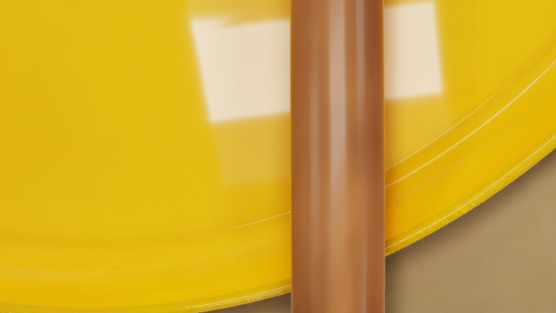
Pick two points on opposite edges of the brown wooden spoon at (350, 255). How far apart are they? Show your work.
Physical size ≈ 1.1 cm
Endpoints: (291, 256), (384, 255)
Size in pixels = √((384 - 291)² + (256 - 255)²) = 93 px
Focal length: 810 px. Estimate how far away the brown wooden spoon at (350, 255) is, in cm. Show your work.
Depth = focal length · physical size / size in pixels = 810 · 1.1 / 93 = 9.6 cm
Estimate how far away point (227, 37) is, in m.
0.103
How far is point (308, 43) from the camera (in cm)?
8.9
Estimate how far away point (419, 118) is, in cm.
10.6
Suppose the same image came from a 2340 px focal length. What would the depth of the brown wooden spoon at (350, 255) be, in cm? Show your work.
Depth = focal length · physical size / size in pixels = 2340 · 1.1 / 93 = 27.7 cm
